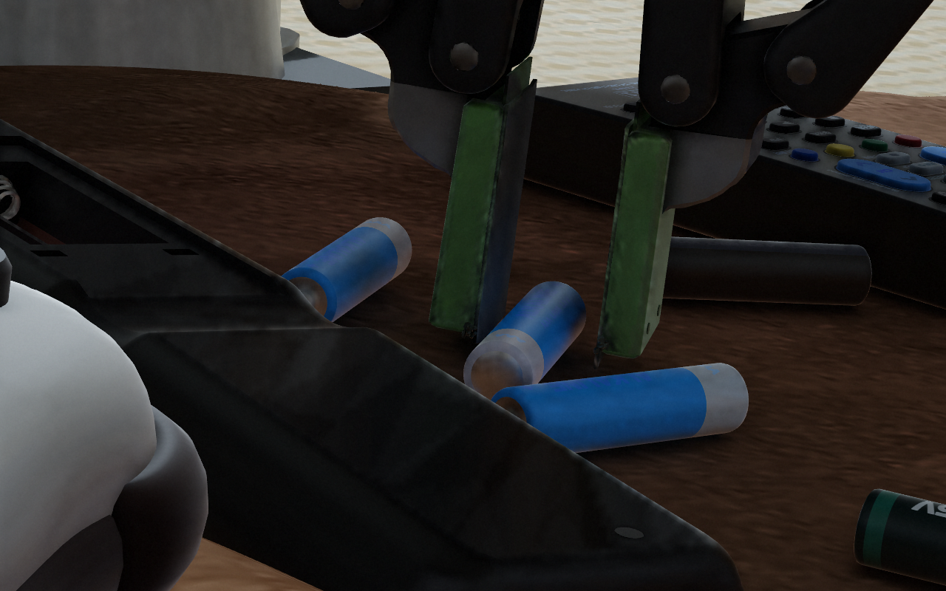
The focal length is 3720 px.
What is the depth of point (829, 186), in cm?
65.0
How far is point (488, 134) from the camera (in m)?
0.564
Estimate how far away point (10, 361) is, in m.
0.275
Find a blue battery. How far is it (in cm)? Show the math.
Pixel: (652, 404)
Endpoints: (617, 374), (625, 446)
Size in pixels = sqrt((625 - 617)^2 + (446 - 374)^2) = 72 px
True size ≈ 1.0 cm
Depth = focal length * true size / size in pixels = 3720 * 1.0 / 72 = 51.7 cm
